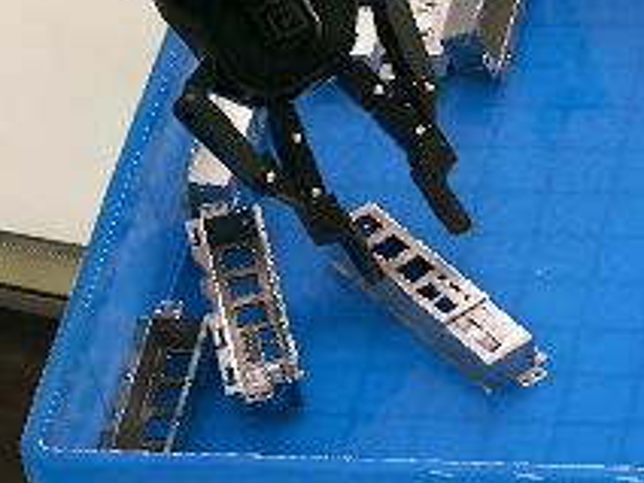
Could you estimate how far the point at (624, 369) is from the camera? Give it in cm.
~215 cm.
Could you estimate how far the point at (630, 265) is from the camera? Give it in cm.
~220 cm.
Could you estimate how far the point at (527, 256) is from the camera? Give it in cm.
~221 cm.
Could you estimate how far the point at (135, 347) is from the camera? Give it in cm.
~217 cm.
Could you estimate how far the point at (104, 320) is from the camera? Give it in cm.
~215 cm.
